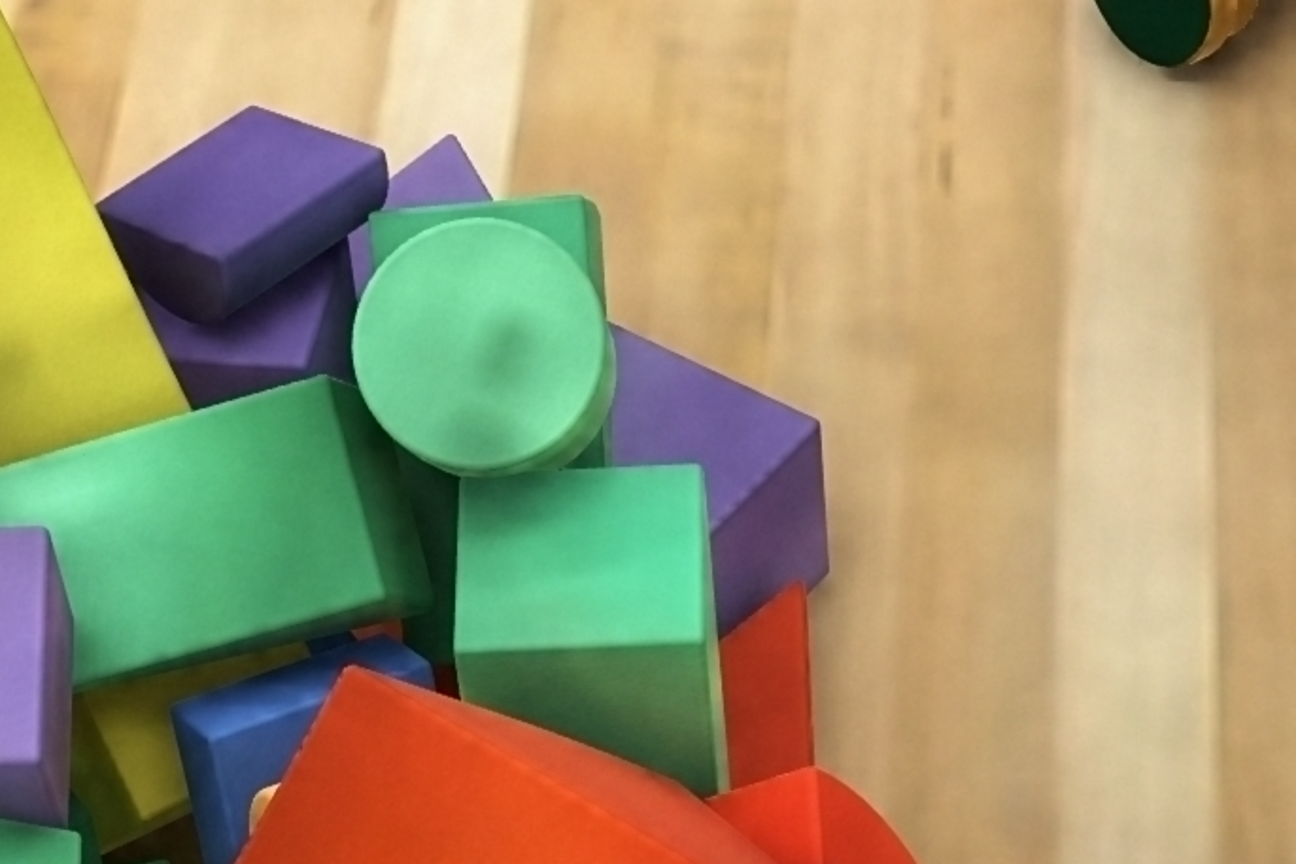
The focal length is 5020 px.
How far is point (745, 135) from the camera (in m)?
0.957
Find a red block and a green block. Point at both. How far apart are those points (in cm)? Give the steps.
Red block: at (439, 863), depth ≈ 71.1 cm
Green block: at (501, 341), depth ≈ 74.2 cm
Difference in the image plane ≈ 7.6 cm
Depth difference = 74.2 - 71.1 = 3.1 cm
Distance = sqrt(difference in the image plane^2 + depth difference^2) = sqrt(7.6^2 + 3.1^2) = 8.2 cm
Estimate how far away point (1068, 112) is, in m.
0.951
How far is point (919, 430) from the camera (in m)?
0.897
